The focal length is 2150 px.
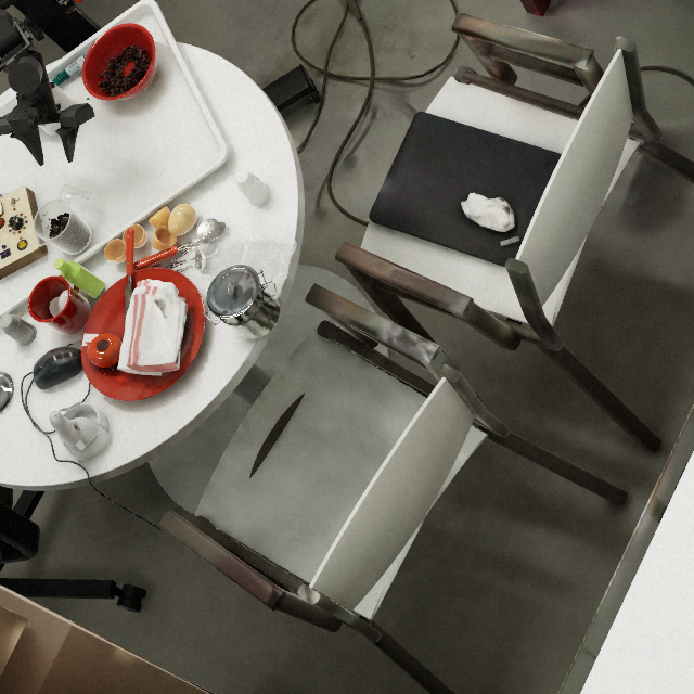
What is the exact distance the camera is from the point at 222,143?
3930 millimetres

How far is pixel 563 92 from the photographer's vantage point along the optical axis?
14.999 ft

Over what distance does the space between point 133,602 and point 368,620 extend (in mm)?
782

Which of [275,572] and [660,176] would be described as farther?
[660,176]

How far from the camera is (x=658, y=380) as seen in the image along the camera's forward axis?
421.4 cm

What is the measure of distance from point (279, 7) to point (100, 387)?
58.24 inches

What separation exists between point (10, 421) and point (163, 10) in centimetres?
156.3

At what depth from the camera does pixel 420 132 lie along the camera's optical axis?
416.1 cm

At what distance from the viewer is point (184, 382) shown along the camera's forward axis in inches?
149.74

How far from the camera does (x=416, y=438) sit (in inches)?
140.58

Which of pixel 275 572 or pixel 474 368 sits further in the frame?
pixel 474 368

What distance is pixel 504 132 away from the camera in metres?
4.126

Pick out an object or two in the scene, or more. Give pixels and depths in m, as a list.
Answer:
- red bowl (111, 45): 4.141 m
- clear jug (77, 244): 3.992 m
- white chair (405, 257): 4.103 m
- striped towel (157, 324): 3.786 m

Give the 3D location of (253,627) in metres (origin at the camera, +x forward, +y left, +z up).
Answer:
(4.412, 0.192, -0.574)

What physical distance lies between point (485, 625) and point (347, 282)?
0.851 m

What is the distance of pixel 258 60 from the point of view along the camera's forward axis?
196.26 inches

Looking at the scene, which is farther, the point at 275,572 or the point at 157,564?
the point at 157,564

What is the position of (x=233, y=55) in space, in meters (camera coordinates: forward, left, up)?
(5.024, 0.264, 0.679)
